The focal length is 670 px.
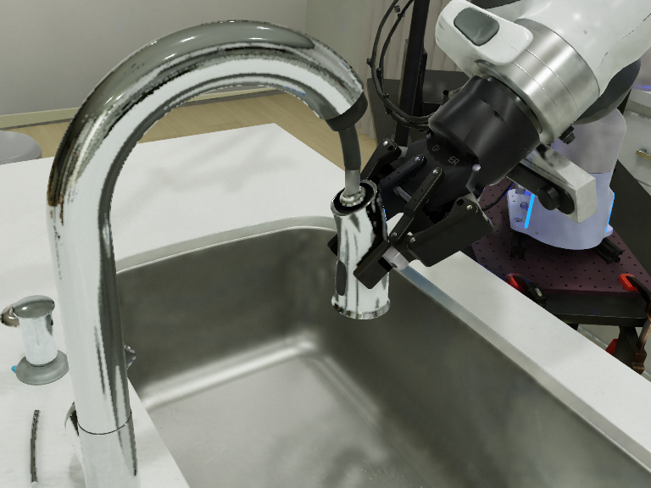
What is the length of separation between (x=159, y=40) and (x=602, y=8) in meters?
0.311

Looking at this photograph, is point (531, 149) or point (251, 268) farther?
point (251, 268)

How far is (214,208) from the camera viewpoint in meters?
1.013

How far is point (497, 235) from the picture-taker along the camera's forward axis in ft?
4.167

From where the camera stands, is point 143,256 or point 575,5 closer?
point 575,5

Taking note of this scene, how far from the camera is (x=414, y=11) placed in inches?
55.06

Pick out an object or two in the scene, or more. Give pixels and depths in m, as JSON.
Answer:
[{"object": "slender metal rod", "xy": [33, 447], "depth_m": 0.595}, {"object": "chrome soap dispenser stem", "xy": [36, 315], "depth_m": 0.638}]

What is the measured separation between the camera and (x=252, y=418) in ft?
3.202

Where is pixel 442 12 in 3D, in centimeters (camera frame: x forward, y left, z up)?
(49.6, -8.7, 17.2)

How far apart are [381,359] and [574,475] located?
1.108 feet

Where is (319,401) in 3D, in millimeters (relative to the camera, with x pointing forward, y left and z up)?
(1016, 10, -239)

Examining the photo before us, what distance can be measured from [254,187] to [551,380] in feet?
1.823

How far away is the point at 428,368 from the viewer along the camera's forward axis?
0.920 m

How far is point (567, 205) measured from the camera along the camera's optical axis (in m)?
0.534

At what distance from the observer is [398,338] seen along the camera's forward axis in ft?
3.161

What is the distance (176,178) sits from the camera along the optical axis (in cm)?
109.0

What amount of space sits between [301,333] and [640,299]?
0.578 metres

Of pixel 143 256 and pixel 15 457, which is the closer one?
pixel 15 457
